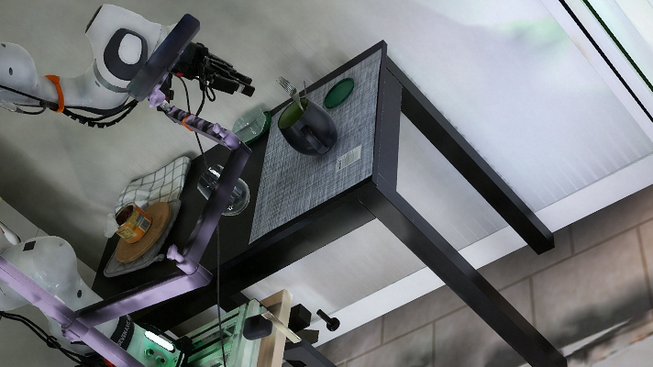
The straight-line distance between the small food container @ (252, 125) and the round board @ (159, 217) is 0.33 m.
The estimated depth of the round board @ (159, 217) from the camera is 2.69 m.
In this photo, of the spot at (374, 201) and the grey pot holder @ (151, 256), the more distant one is the grey pot holder @ (151, 256).
